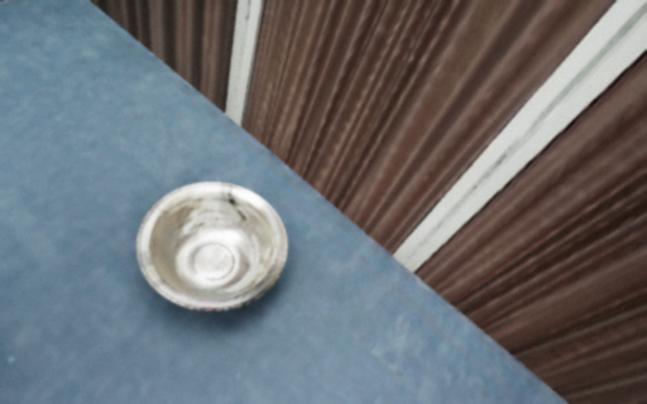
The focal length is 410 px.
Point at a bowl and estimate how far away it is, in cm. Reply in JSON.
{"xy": [210, 239], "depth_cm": 43.5}
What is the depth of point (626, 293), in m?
0.667
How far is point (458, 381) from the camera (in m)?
0.419
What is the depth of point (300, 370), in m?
0.385
